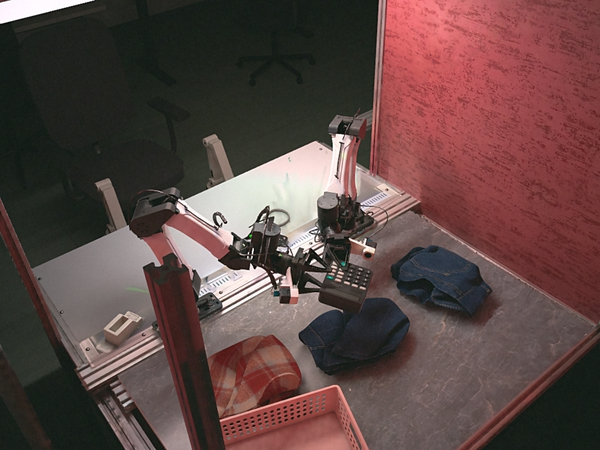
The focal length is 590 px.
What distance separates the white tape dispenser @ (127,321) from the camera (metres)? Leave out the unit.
1.67
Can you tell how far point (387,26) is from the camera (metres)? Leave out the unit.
1.90
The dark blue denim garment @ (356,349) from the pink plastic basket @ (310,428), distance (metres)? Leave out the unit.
0.24
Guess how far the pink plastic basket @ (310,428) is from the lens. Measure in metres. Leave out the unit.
1.44
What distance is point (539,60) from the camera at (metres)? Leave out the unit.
1.51
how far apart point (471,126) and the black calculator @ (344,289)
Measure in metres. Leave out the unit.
0.67
